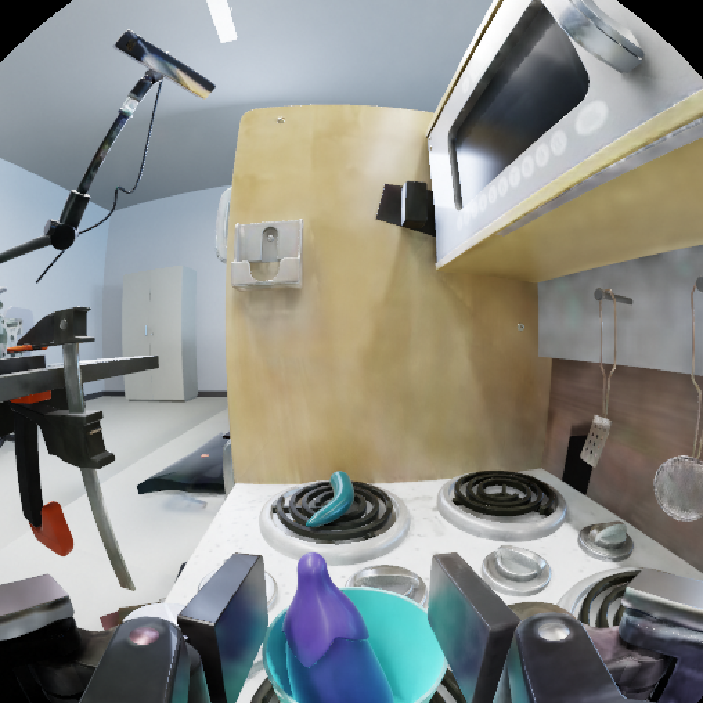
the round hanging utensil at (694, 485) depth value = 10.7 cm
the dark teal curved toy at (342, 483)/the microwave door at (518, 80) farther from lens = the dark teal curved toy
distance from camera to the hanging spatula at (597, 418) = 21.2 cm
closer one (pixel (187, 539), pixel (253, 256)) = pixel (253, 256)
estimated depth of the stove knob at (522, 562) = 16.4 cm
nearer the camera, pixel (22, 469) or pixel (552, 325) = pixel (22, 469)
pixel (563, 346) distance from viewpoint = 30.3 cm
